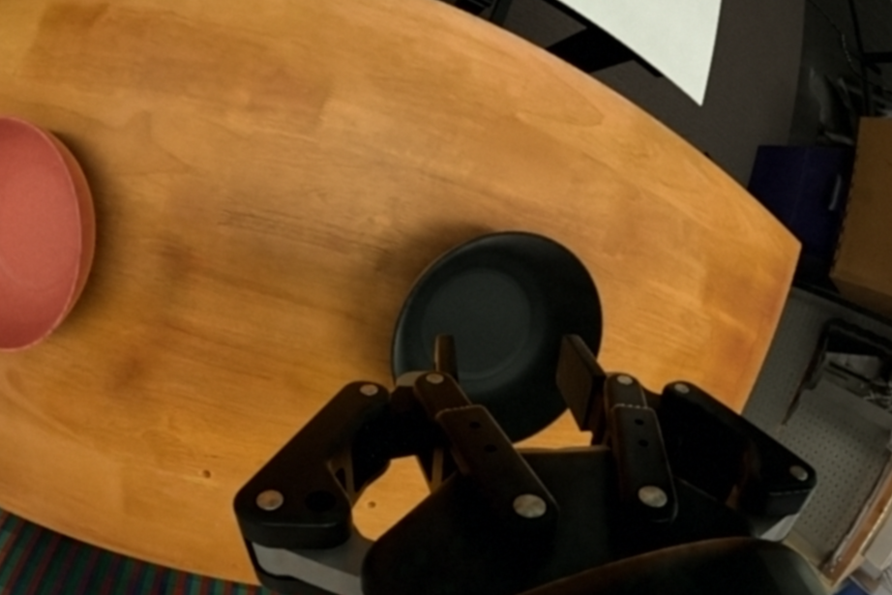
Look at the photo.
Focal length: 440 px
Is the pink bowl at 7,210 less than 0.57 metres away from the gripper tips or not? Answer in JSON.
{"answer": true}

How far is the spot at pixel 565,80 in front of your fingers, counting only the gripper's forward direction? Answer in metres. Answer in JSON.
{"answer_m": 0.218}

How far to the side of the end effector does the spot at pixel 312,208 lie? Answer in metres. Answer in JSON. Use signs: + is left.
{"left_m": 0.118}

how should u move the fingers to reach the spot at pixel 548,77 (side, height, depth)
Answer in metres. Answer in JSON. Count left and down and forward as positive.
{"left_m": -0.067, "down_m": -0.150, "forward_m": 0.213}

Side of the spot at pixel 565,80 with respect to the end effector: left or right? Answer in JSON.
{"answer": "right"}

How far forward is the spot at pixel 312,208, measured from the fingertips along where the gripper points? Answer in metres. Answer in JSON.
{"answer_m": 0.156}

